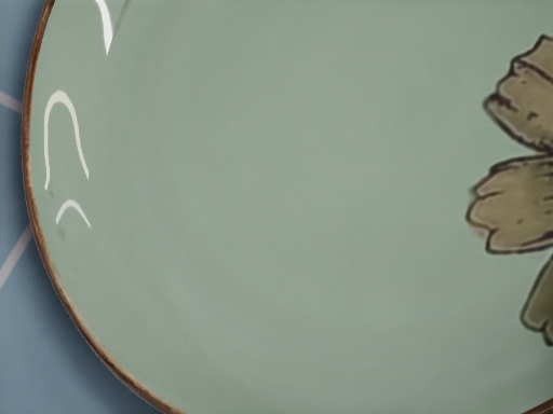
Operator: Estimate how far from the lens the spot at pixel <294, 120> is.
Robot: about 551 mm
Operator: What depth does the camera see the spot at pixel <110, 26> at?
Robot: about 569 mm
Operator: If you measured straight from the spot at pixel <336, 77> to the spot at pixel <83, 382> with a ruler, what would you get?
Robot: about 107 mm
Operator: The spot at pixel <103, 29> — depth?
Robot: about 568 mm
